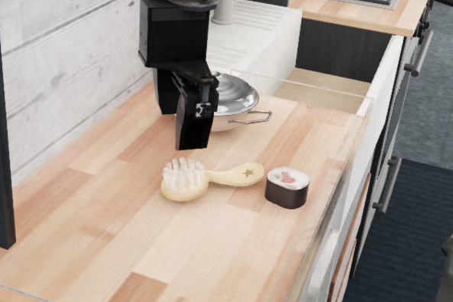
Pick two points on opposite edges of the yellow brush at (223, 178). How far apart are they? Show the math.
Real size: about 8.5 cm
Opposite edges: (164, 178), (261, 178)
Apparent size = 261 - 164 = 97 px
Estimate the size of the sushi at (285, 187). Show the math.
Real size: about 3.5 cm
Opposite edges: (266, 184), (308, 191)
Apparent size = sqrt((308 - 266)^2 + (191 - 184)^2) = 43 px
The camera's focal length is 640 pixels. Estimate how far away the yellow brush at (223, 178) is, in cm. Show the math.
Distance = focal length * real size / apparent size = 640 * 8.5 / 97 = 56.1 cm
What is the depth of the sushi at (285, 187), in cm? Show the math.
Distance = focal length * real size / apparent size = 640 * 3.5 / 43 = 52.1 cm
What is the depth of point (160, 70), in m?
0.515
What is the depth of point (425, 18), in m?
1.107
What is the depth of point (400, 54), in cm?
96.4
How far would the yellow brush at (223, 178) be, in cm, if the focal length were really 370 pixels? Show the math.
Distance = focal length * real size / apparent size = 370 * 8.5 / 97 = 32.4 cm
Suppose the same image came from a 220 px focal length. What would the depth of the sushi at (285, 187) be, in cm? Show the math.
Distance = focal length * real size / apparent size = 220 * 3.5 / 43 = 17.9 cm
